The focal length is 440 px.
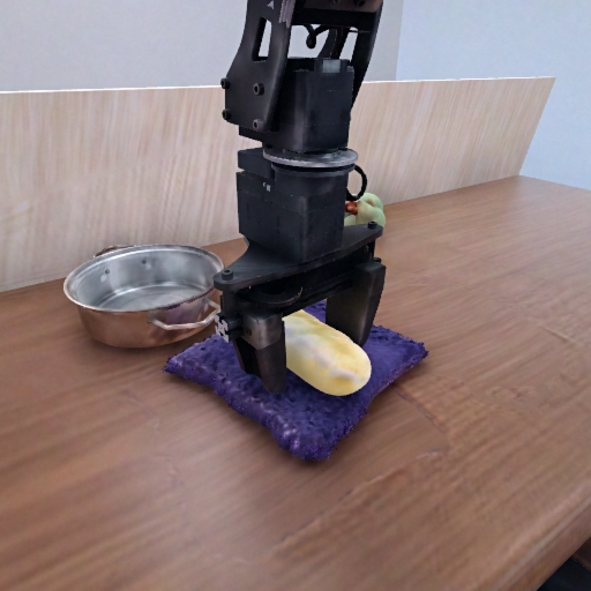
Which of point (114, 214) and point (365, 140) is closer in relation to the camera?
point (114, 214)

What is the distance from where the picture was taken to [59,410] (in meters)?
0.22

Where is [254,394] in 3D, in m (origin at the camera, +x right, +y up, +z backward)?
(-0.020, -0.049, -0.218)

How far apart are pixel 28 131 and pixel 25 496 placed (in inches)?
9.67

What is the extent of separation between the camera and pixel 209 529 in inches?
6.64

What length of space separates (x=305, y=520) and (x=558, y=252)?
0.37 m

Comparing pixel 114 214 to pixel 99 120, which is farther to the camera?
pixel 114 214

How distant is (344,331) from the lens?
0.810ft

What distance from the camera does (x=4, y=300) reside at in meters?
0.32

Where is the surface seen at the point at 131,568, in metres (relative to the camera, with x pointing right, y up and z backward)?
(-0.058, -0.097, -0.155)

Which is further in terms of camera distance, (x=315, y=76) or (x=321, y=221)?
(x=321, y=221)

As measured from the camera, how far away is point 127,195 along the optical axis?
36.2 cm

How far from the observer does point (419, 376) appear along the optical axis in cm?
25.0

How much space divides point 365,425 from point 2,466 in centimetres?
16.5

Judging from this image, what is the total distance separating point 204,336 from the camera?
0.934 feet

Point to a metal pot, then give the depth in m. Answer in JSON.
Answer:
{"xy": [182, 306], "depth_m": 0.268}

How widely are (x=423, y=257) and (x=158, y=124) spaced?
0.25 m

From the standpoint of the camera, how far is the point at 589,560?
0.18 meters
